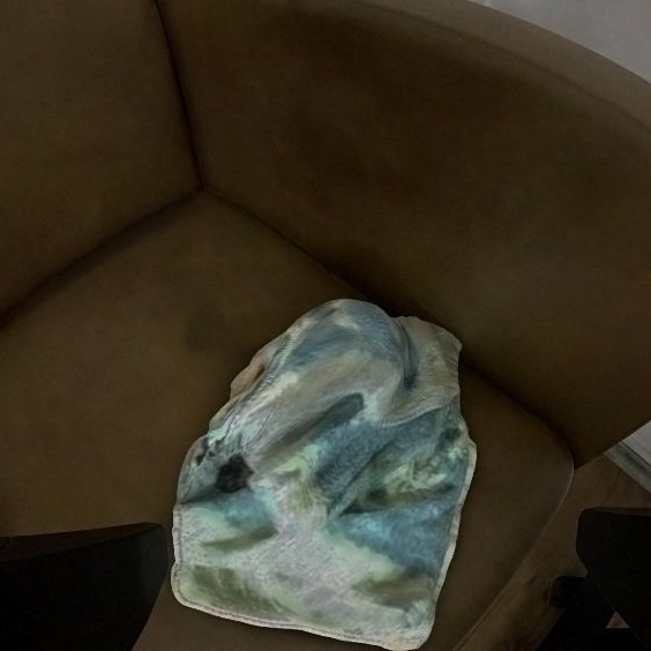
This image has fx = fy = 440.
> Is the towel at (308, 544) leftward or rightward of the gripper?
Left.
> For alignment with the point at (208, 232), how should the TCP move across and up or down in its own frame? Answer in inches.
Left: 5.4 in, up: 7.2 in.
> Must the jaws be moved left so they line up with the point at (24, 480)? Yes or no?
Yes.
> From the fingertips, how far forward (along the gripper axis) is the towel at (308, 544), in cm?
Approximately 16.5 cm.
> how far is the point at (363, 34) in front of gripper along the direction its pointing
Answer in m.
Approximately 0.132 m.
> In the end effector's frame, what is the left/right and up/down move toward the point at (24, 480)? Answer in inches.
Left: 9.6 in, down: 2.2 in.
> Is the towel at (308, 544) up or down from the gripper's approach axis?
Down.
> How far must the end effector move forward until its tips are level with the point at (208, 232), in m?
Approximately 0.361 m.
